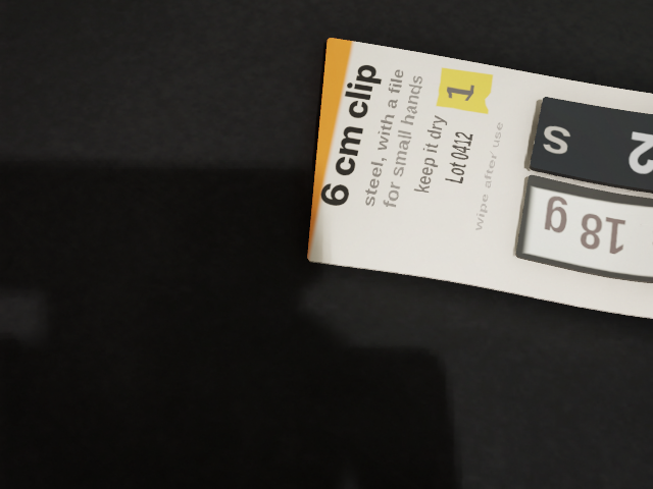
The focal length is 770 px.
**How much distance separates the camera from pixel [512, 257]?**
approximately 18.0 centimeters

**camera distance: pixel [227, 485] less than pixel [121, 172]? Reply YES or NO.**
YES

**So how far away from us is the flat clip packaging at pixel [482, 211] in this picture?**
approximately 18.5 centimeters

**Estimate the distance that separates the flat clip packaging at pixel [482, 211] and pixel [603, 154].**
approximately 3.2 centimeters

**How long would a straight line from pixel [121, 172] to pixel [49, 436] be?**
approximately 6.6 centimeters

**Are the camera and pixel [49, 436] separated by more than 10 centimeters? Reply YES or NO.**
YES

